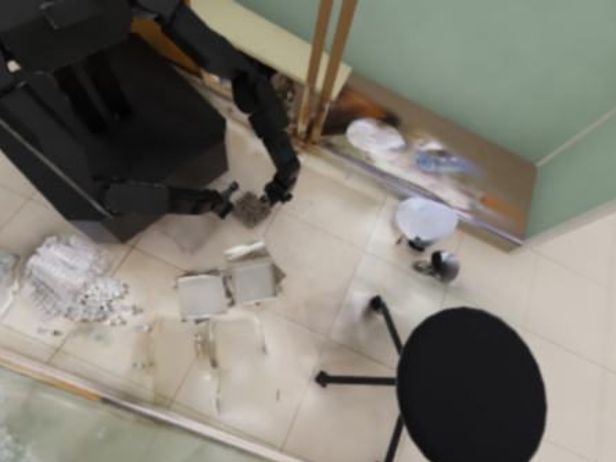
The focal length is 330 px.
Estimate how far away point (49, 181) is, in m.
1.02
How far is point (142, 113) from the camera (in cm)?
115.4
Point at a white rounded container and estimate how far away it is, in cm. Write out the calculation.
Position in the image: (436, 219)
Opposite edges: (406, 199), (443, 237)
Size in pixels = √((443 − 406)² + (237 − 199)²) = 53 px
Physical size ≈ 23.5 cm
Distance = focal length × physical size / size in pixels = 330 × 23.5 / 53 = 146.3 cm
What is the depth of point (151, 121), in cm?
115.2
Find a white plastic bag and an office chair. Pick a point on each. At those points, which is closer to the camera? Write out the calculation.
White plastic bag: at (365, 128), depth ≈ 141.7 cm
Office chair: at (500, 426), depth ≈ 81.8 cm
Depths: 81.8 < 141.7
Closer: office chair
